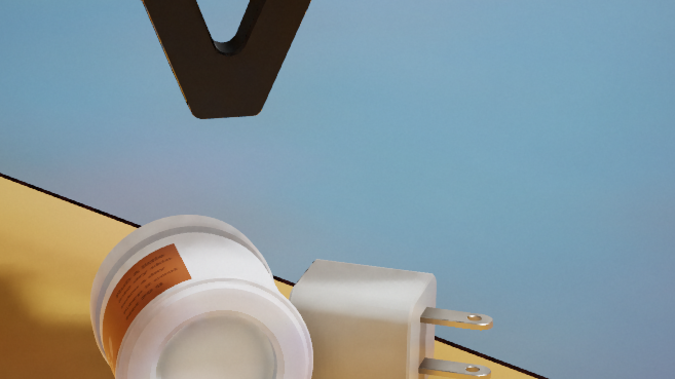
* **estimated 3D distance, the spot at <182, 286> to the spot at <176, 19> (millimetres):** 63
* **foreground pick, the spot at <538, 265> vs the spot at <182, 286>:** spot at <182, 286>
* **sensor-to-spot at <330, 152> distance (millimetres):** 787
* **the spot at <119, 158> or the spot at <113, 364> farther away:** spot at <119, 158>
* **estimated depth of the spot at <176, 19> (millimetres):** 542
* **measured depth of the spot at <99, 230> (millimetres):** 721
* **the spot at <330, 152> / the spot at <113, 364> distance (millimetres):** 208
* **the spot at <99, 230> distance from the spot at <119, 158> (millimetres):** 58
